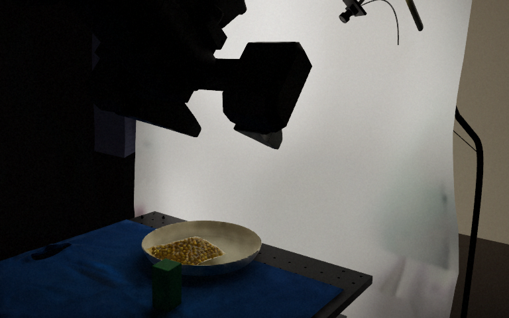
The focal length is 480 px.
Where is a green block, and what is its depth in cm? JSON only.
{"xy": [166, 277], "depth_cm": 62.2}
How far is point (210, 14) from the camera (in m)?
0.34
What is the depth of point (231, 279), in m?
0.73
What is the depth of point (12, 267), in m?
0.75
